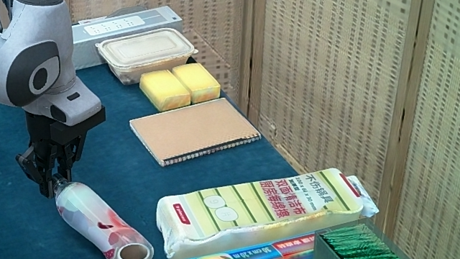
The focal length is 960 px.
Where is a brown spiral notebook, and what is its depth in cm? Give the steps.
Location: (218, 124)
Opposite edges: (143, 144), (245, 119)
Span in the image = sqrt((245 - 143)^2 + (144 - 119)^2) = 105 px
Real span ≈ 21.0 cm
Distance = focal length * real span / span in the image = 960 * 21.0 / 105 = 192.0 cm
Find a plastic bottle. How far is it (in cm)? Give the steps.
Location: (77, 208)
Opposite edges: (87, 239), (114, 211)
Span in the image = sqrt((114 - 87)^2 + (239 - 211)^2) = 39 px
Real span ≈ 5.9 cm
Distance = focal length * real span / span in the image = 960 * 5.9 / 39 = 145.2 cm
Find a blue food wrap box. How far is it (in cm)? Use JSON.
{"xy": [269, 257], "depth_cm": 149.4}
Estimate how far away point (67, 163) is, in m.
1.55
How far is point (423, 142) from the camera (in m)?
2.03
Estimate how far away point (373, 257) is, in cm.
143.6
